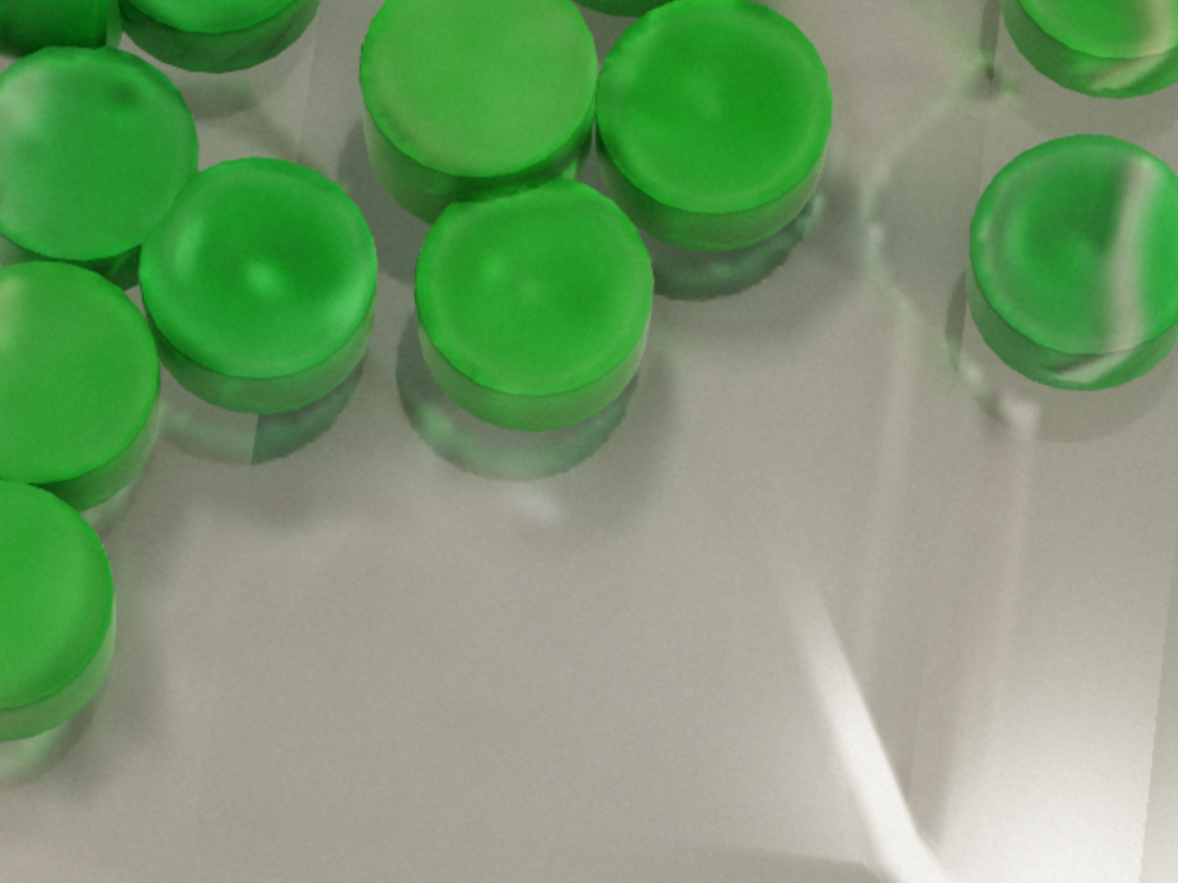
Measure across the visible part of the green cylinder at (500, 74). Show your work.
Physical span ≈ 1.9 cm
Endpoints: (363, 116), (594, 46)
Span in pixels = √((594 - 363)² + (116 - 46)²) = 241 px
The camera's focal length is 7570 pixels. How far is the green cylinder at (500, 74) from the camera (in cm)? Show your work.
Depth = focal length · physical span / span in pixels = 7570 · 1.9 / 241 = 59.7 cm
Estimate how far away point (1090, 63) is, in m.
0.604
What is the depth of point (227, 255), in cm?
59.9
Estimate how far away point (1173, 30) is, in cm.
60.3
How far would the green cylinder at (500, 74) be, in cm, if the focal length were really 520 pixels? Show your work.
Depth = focal length · physical span / span in pixels = 520 · 1.9 / 241 = 4.1 cm
